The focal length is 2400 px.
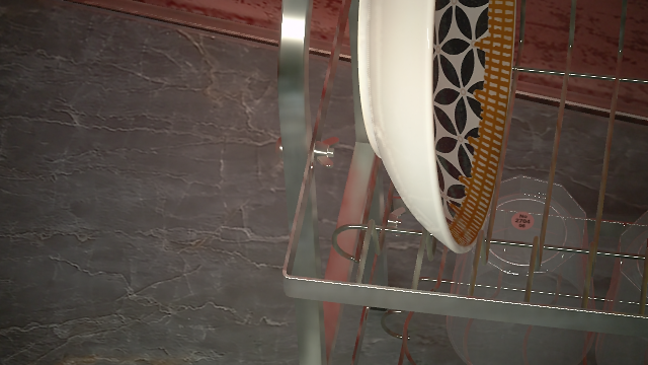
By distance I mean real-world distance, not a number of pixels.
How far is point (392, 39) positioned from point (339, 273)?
11.27 inches

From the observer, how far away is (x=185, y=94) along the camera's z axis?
1.514 metres

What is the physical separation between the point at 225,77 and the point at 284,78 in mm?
510

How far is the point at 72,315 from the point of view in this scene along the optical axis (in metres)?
1.404

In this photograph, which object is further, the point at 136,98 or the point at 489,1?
the point at 136,98

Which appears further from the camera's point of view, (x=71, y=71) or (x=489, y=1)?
(x=71, y=71)

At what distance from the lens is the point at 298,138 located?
1040mm

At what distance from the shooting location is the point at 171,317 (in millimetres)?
1401

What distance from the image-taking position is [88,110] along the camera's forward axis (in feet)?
4.948

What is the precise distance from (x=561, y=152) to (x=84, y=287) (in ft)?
0.995

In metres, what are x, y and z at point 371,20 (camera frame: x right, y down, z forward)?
(0.019, -0.066, 0.980)

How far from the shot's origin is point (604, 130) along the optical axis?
148.4 cm

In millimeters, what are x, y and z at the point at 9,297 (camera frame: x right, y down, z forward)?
(-185, 68, 1415)

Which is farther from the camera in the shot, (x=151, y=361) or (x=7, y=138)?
(x=7, y=138)

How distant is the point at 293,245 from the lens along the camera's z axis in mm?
1017

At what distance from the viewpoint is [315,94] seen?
4.955 feet

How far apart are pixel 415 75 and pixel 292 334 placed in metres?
0.461
